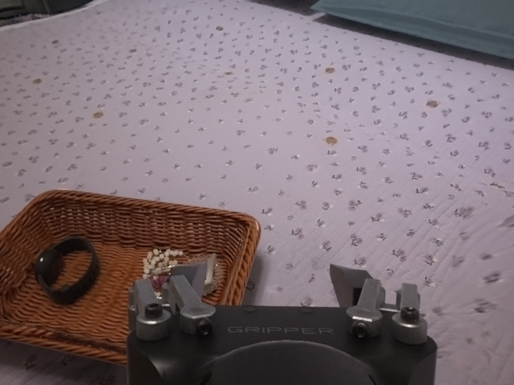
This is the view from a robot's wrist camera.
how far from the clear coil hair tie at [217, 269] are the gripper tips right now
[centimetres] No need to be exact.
23 cm

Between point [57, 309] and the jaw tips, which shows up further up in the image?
the jaw tips

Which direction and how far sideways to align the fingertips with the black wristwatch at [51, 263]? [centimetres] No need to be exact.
left by 24 cm

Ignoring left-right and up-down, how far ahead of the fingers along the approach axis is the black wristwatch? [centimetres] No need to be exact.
21 cm

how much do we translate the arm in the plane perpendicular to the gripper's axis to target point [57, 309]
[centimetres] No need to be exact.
left by 22 cm, then down by 10 cm

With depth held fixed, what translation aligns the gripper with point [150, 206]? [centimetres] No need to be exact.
left by 13 cm, then up by 0 cm

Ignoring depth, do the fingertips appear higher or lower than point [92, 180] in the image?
lower

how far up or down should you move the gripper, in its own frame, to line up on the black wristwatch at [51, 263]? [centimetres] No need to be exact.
down by 6 cm

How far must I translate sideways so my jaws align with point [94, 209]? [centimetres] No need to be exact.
left by 21 cm

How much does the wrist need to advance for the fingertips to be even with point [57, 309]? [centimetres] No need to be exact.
18 cm

